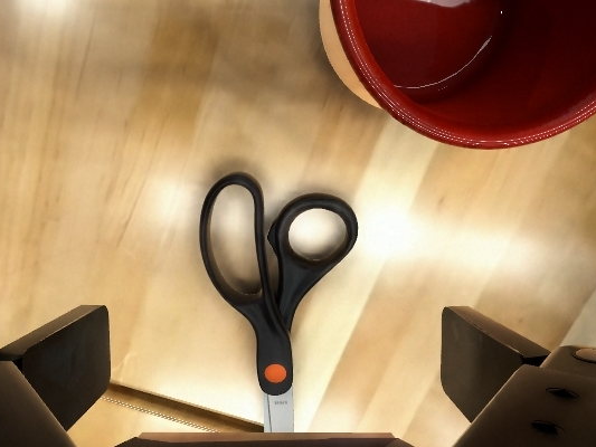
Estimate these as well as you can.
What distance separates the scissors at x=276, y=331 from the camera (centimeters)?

20.9 centimeters

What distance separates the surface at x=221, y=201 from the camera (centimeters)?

20.5 centimeters

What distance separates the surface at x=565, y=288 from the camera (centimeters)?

22.7 centimeters

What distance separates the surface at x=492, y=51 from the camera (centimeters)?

18.4 centimeters

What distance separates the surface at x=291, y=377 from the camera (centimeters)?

21.8 centimeters

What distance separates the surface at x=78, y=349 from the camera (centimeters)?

9.5 centimeters

